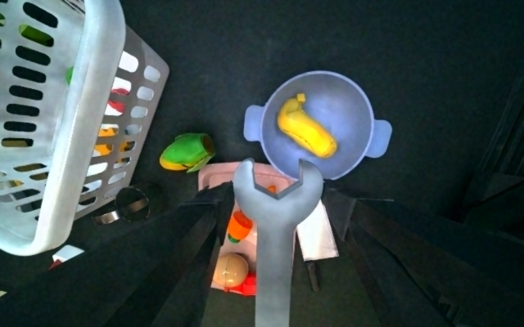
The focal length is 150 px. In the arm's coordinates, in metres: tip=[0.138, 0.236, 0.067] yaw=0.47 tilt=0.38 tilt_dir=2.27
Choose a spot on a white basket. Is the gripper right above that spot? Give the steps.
White basket: pixel (73, 110)
Spot straight below the gripper: (276, 157)
Error right in the picture ≈ -0.161 m
Error up in the picture ≈ 0.048 m
Picture right, in the arm's axes = (cos(yaw), sin(yaw)) = (cos(0.47), sin(0.47)) = (0.892, 0.453)
Picture up, in the arm's axes = (-sin(yaw), cos(yaw)) = (-0.453, 0.892)
Move = error right × picture right + error up × picture up = -0.161 × (0.892, 0.453) + 0.048 × (-0.453, 0.892) = (-0.165, -0.030) m
New position = tip + move = (0.138, 0.236) + (-0.165, -0.030) = (-0.027, 0.206) m
Length of the move = √((-0.165)² + (-0.030)²) = 0.168 m
Lined up (within 0.02 m)? 0.168 ≥ 0.02, so no
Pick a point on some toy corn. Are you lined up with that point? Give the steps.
Toy corn: pixel (191, 150)
Spot straight below the gripper: (276, 157)
Error right in the picture ≈ -0.105 m
Error up in the picture ≈ 0.010 m
Picture right, in the arm's axes = (cos(yaw), sin(yaw)) = (cos(0.47), sin(0.47)) = (0.892, 0.453)
Picture up, in the arm's axes = (-sin(yaw), cos(yaw)) = (-0.453, 0.892)
Move = error right × picture right + error up × picture up = -0.105 × (0.892, 0.453) + 0.010 × (-0.453, 0.892) = (-0.098, -0.039) m
New position = tip + move = (0.138, 0.236) + (-0.098, -0.039) = (0.040, 0.197) m
Length of the move = √((-0.098)² + (-0.039)²) = 0.105 m
Lined up (within 0.02 m)? 0.105 ≥ 0.02, so no
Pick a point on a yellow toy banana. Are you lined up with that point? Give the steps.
Yellow toy banana: pixel (304, 132)
Spot straight below the gripper: (276, 157)
Error right in the picture ≈ 0.032 m
Error up in the picture ≈ 0.032 m
Picture right, in the arm's axes = (cos(yaw), sin(yaw)) = (cos(0.47), sin(0.47)) = (0.892, 0.453)
Picture up, in the arm's axes = (-sin(yaw), cos(yaw)) = (-0.453, 0.892)
Move = error right × picture right + error up × picture up = 0.032 × (0.892, 0.453) + 0.032 × (-0.453, 0.892) = (0.014, 0.043) m
New position = tip + move = (0.138, 0.236) + (0.014, 0.043) = (0.152, 0.279) m
Length of the move = √(0.014² + 0.043²) = 0.045 m
Lined up (within 0.02 m)? 0.045 ≥ 0.02, so no
